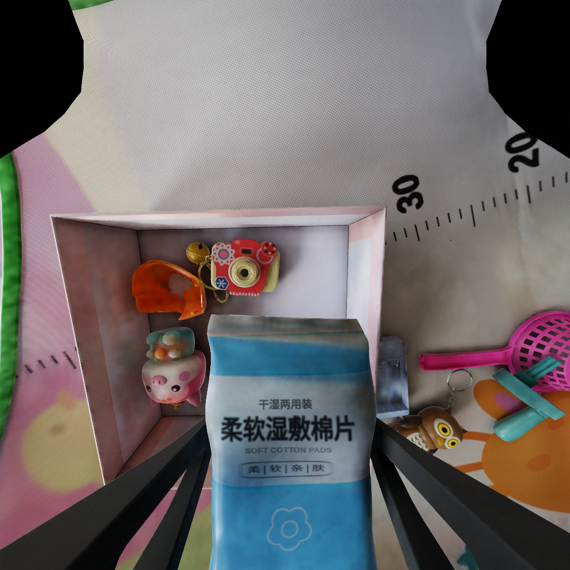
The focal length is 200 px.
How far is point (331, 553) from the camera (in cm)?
7.6
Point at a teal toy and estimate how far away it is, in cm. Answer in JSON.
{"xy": [527, 418], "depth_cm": 18.9}
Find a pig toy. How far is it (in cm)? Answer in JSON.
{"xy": [167, 376], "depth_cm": 15.5}
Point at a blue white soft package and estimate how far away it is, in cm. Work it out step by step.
Position in the image: (290, 408)
Edge pixels: (209, 442), (372, 441)
Size in the image = sqrt((372 - 209)^2 + (442 - 441)^2) = 163 px
Physical size: about 6.5 cm
Distance = focal length * physical size / size in the image = 200 * 6.5 / 163 = 8.0 cm
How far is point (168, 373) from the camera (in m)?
0.155
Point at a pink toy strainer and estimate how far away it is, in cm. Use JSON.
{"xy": [470, 362], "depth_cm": 19.6}
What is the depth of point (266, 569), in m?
0.075
